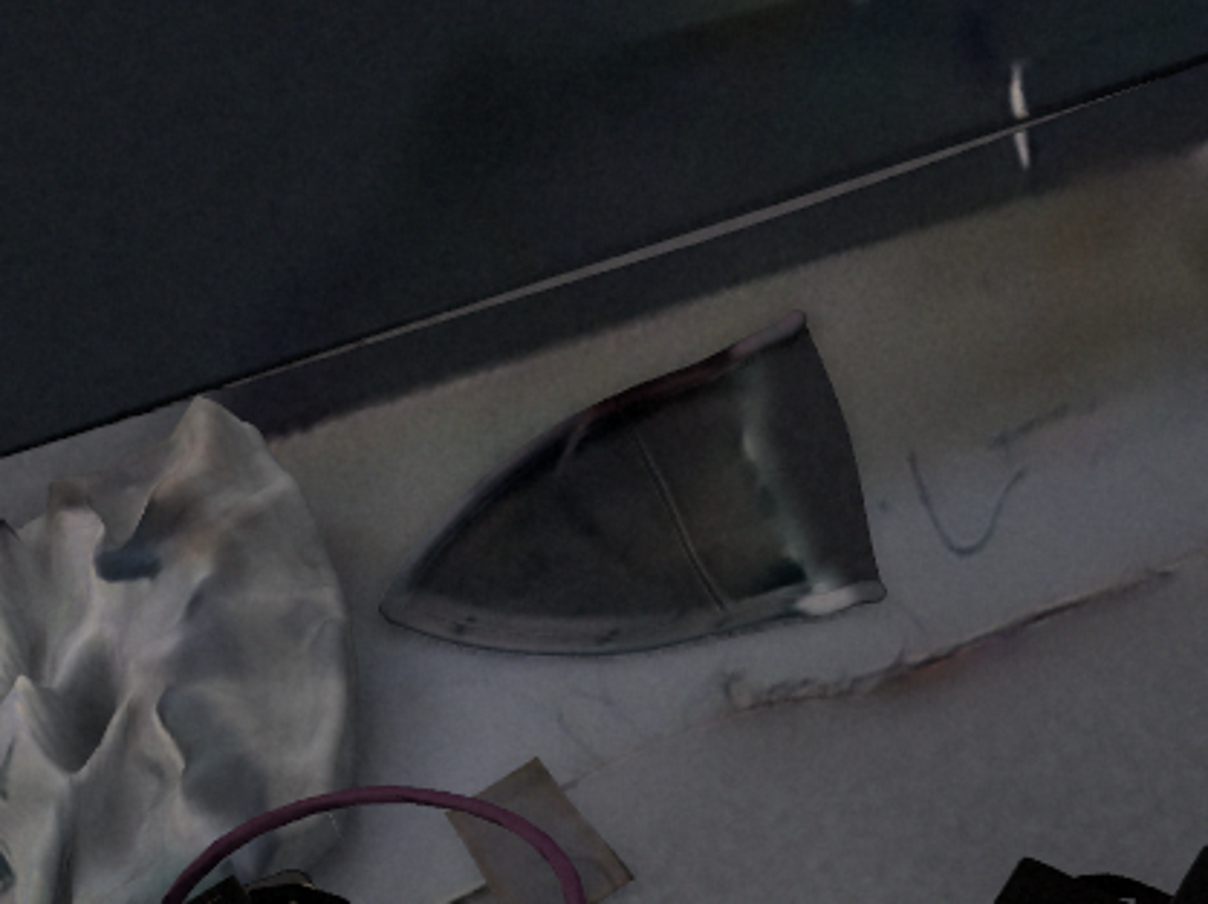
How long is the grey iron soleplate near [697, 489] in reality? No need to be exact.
Roughly 0.2 m
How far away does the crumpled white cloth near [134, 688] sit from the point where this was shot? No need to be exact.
Roughly 2.5 m
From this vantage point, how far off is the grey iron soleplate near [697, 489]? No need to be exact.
Roughly 2.5 m
